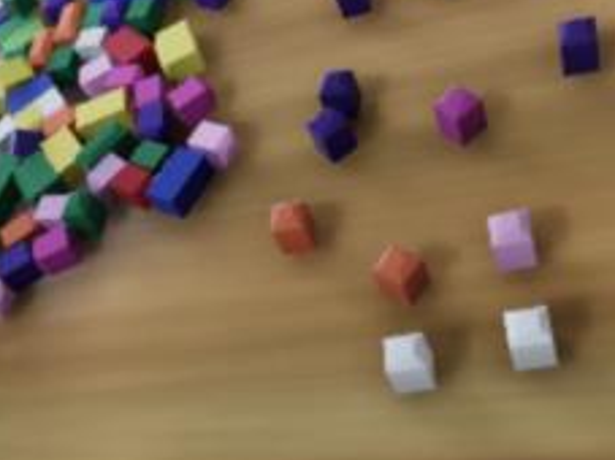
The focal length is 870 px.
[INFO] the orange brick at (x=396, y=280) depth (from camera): 186 mm
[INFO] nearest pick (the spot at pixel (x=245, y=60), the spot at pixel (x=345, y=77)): the spot at pixel (x=345, y=77)
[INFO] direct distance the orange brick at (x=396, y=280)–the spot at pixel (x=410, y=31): 88 mm
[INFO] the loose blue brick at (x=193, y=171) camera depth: 228 mm
